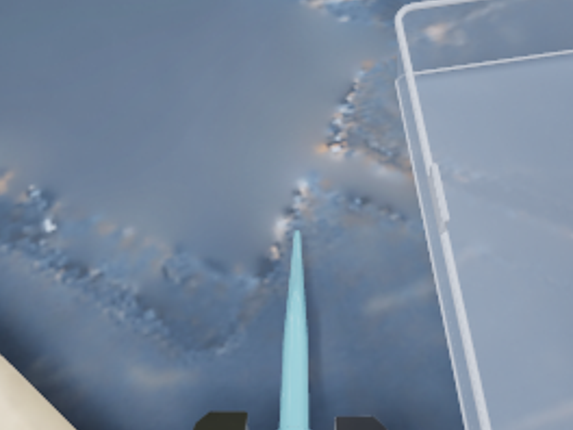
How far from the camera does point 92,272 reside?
0.524ft

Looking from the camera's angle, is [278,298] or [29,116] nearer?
[278,298]

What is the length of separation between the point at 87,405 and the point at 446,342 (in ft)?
0.302

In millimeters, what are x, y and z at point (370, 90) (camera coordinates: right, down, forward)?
(27, -40, 184)

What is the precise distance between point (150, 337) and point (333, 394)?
0.049m

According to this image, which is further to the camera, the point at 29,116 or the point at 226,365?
the point at 29,116

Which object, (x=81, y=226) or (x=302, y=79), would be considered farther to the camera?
(x=302, y=79)

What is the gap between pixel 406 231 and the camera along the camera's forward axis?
6.39 inches

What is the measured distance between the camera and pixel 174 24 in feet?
0.648

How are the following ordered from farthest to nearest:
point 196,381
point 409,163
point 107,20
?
1. point 107,20
2. point 409,163
3. point 196,381

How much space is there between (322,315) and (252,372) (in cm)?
2.3

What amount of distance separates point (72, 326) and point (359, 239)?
8.0cm

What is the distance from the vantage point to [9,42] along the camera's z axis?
0.196 metres

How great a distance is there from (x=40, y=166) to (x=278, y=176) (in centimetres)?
7.2

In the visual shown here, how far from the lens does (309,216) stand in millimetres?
165

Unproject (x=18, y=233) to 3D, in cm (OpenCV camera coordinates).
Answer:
(-7.6, 0.5, 16.6)

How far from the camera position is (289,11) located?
0.199 metres

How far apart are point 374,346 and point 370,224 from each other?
1.37 inches

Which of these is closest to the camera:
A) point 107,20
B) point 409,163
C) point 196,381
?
point 196,381

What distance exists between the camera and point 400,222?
164mm

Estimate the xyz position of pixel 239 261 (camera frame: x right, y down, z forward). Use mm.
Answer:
(-13, 13, 160)

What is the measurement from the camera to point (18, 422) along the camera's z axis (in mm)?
128

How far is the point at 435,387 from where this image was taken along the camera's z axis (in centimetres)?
14.4
